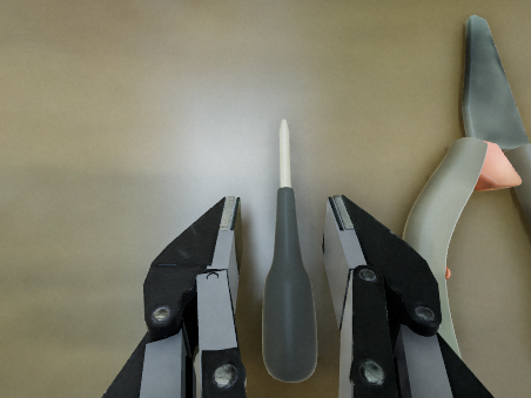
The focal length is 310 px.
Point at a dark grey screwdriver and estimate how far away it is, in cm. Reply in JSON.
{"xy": [288, 292], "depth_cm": 11.6}
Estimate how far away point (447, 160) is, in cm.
13.6
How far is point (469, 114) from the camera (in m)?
0.144
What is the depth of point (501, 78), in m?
0.147
